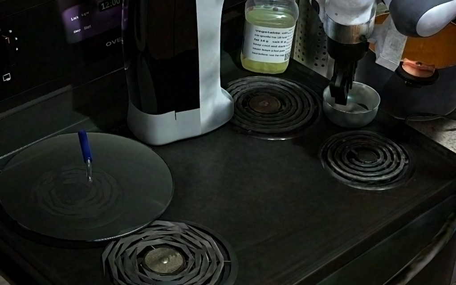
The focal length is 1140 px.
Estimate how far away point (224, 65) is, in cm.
231.2
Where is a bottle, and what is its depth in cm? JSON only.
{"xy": [273, 33], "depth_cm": 224.0}
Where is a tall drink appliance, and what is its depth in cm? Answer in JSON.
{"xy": [165, 52], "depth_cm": 199.0}
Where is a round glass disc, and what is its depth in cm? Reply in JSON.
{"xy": [37, 183], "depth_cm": 190.9}
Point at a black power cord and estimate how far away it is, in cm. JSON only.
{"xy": [422, 115], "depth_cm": 223.6}
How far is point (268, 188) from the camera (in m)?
2.01
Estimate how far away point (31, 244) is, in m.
1.86
